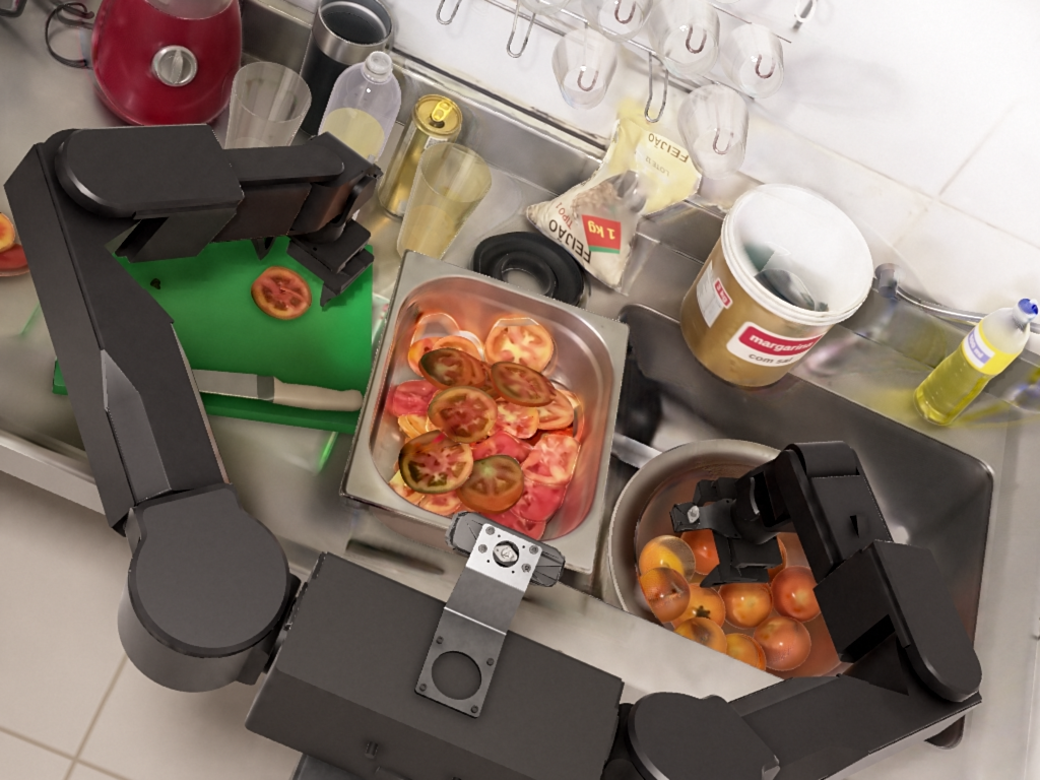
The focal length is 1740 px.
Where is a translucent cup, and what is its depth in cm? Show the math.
Pixel: (431, 211)
Edges: (410, 195), (473, 212)
Size in pixels = √((473 − 410)² + (212 − 195)²) = 65 px
Real size ≈ 7.2 cm
Distance = focal length × real size ÷ size in pixels = 1740 × 7.2 ÷ 65 = 192.7 cm
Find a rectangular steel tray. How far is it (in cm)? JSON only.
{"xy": [587, 354], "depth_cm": 191.4}
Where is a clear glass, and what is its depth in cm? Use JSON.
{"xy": [739, 46], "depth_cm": 177.0}
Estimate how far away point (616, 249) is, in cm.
205.1
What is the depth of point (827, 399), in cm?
210.7
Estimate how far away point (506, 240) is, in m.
2.04
